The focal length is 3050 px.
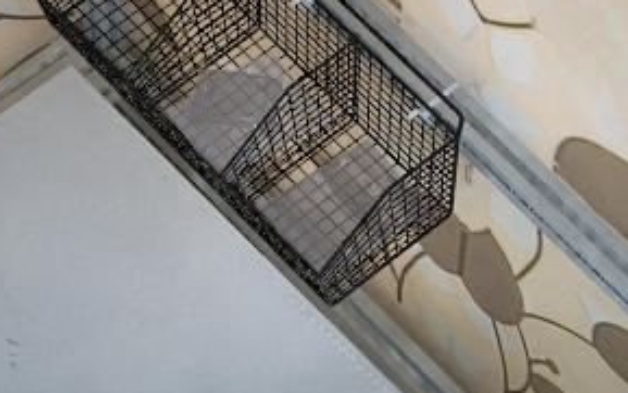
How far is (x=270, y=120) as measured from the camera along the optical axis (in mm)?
2392

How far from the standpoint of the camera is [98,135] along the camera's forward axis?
2.845 m

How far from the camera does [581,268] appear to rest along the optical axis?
2.330 meters

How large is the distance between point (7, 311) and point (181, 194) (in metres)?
0.196

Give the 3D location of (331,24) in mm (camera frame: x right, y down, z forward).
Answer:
(14, -136, 2418)

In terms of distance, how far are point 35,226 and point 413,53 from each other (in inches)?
21.25

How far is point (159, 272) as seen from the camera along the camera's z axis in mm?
2773

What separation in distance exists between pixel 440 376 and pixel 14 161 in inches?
17.45

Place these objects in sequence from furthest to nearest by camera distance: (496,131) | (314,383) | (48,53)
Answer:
(48,53) → (314,383) → (496,131)

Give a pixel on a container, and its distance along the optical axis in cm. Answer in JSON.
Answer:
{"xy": [261, 94], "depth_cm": 246.1}

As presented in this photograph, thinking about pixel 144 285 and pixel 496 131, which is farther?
pixel 144 285

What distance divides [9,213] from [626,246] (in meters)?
0.714

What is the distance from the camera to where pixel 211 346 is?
2736mm

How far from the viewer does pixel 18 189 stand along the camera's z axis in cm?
281.5

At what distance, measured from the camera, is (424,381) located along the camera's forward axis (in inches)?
109.14

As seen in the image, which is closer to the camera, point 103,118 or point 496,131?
point 496,131

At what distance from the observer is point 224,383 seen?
8.918 ft

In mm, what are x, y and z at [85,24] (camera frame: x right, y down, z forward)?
(-219, -165, 2922)
